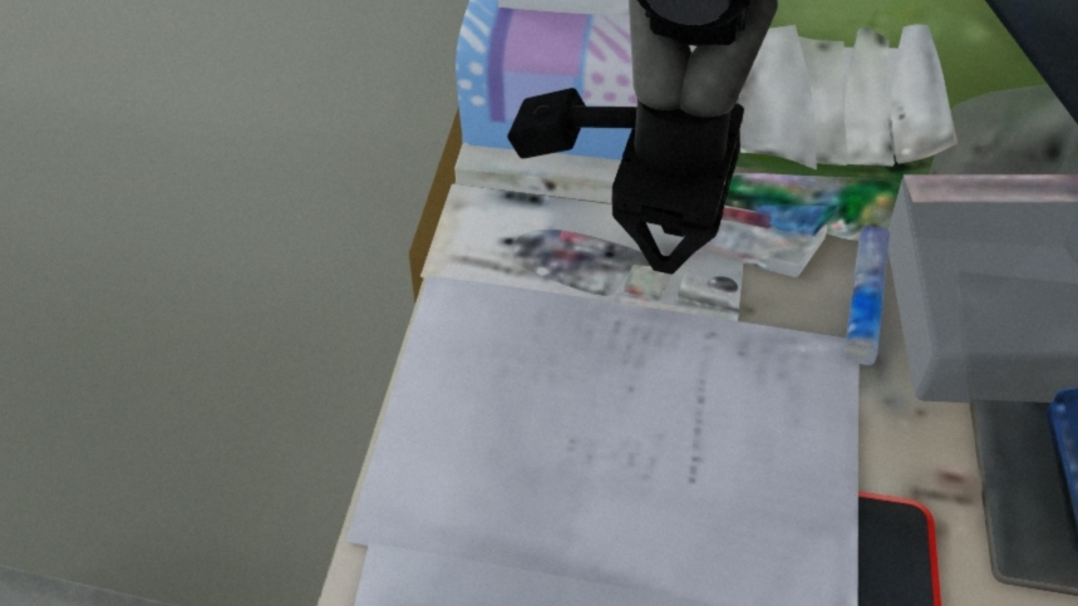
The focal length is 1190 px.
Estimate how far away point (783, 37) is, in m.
0.871
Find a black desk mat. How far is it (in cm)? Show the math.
Pixel: (907, 565)
Endpoints: (858, 565), (937, 565)
Span in the image = 937 - 858 = 79 px
Actual span: about 4.4 cm
Distance from the camera = focal length * actual span / span in the image = 1190 * 4.4 / 79 = 66.3 cm
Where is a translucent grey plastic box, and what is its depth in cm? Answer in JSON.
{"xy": [999, 265], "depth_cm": 78.0}
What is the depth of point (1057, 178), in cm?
80.4
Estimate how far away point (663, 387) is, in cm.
79.2
